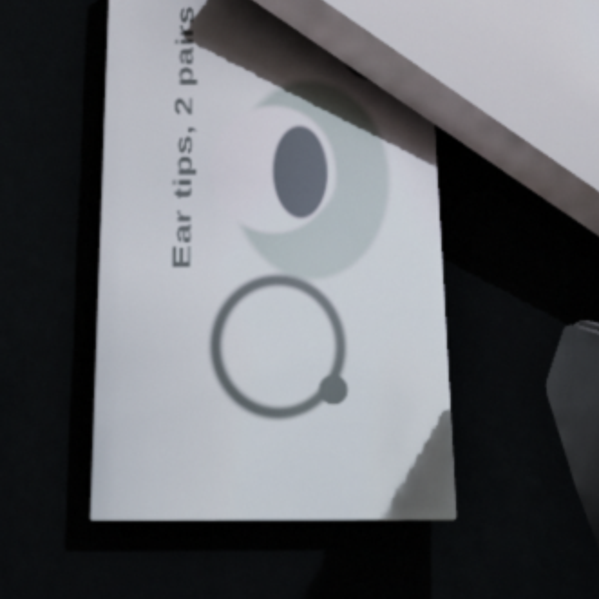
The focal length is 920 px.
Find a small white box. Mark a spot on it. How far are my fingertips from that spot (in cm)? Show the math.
Where the fingertips would meet: at (267, 351), depth ≈ 10.8 cm
Small white box: at (333, 384), depth ≈ 12.6 cm
Forward = object depth - fingertip depth = 12.6 - 10.8 = 1.8 cm
Right of the fingertips ≈ 0.9 cm
Down from the fingertips ≈ 0.8 cm
Distance = sqrt(forward^2 + right^2 + down^2) = sqrt(1.8^2 + 0.9^2 + 0.8^2) = 2.2 cm
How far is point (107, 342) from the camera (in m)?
0.128
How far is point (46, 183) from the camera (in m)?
0.149
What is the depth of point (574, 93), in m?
0.126
